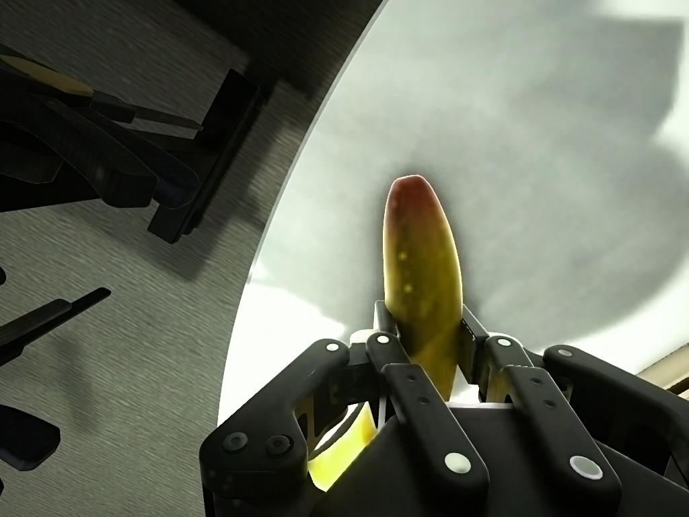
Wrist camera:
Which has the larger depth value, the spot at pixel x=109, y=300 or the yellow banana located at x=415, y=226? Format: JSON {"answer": "spot at pixel x=109, y=300"}
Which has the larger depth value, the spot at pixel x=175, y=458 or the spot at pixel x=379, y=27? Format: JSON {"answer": "spot at pixel x=175, y=458"}
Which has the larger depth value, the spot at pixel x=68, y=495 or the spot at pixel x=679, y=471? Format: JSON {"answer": "spot at pixel x=68, y=495"}
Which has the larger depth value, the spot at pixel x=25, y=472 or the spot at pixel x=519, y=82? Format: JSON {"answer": "spot at pixel x=25, y=472"}
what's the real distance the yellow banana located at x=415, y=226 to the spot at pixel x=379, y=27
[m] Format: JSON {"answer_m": 0.09}
